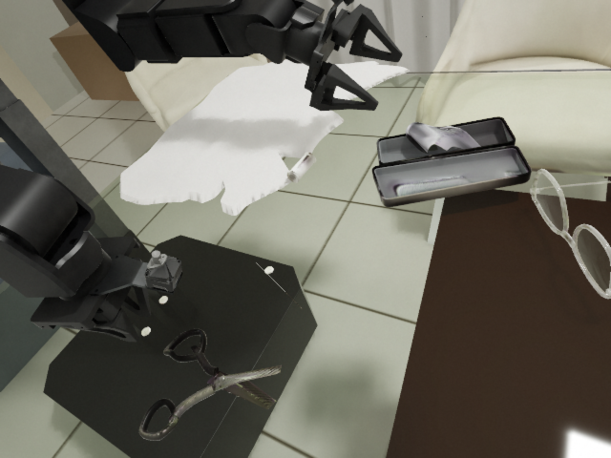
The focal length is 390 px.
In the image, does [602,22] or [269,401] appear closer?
[269,401]

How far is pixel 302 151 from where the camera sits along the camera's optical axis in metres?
0.627

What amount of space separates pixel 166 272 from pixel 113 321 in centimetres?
8.2

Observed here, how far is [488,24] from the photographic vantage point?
1.194m

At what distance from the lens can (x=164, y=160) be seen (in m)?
0.703

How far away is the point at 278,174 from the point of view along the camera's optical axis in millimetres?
603

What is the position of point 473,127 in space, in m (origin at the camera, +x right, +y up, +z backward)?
(0.232, 0.141, -0.541)

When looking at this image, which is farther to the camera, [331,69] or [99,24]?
[99,24]

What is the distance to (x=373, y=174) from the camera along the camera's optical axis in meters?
0.515

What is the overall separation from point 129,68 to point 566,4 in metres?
1.175

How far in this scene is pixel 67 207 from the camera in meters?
0.337

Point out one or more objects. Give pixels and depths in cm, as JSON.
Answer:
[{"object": "white cloth", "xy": [249, 147], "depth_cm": 66.9}, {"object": "white thread spool", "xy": [292, 175], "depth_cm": 58.9}, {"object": "clear framed eyeglasses", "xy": [587, 248], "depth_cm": 35.8}, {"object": "open glasses case", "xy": [497, 162], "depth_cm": 49.0}, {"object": "black handled scissors", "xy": [244, 390], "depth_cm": 38.0}]

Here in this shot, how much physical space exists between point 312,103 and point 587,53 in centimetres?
105.1

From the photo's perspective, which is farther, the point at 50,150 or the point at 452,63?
the point at 452,63

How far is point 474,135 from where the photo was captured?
0.550 m

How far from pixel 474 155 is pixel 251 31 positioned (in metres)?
0.332

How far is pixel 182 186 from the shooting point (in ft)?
2.114

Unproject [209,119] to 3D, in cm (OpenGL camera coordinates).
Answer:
(-18.7, 21.4, -76.6)
